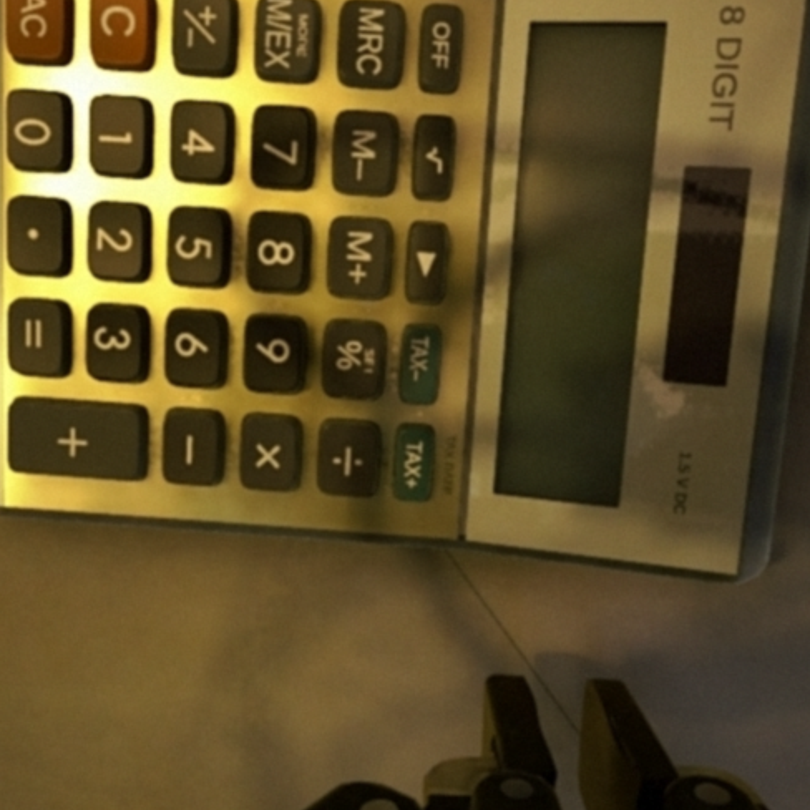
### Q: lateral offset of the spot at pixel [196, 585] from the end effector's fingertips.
Roughly 0.068 m to the left.

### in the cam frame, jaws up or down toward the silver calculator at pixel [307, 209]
Up from the camera's view.

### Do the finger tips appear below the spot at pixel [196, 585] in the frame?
Yes.

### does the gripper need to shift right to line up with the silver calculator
no

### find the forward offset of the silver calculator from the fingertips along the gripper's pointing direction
Roughly 0.008 m ahead of the tips.

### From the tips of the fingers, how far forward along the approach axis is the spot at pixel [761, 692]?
Something like 0.020 m.

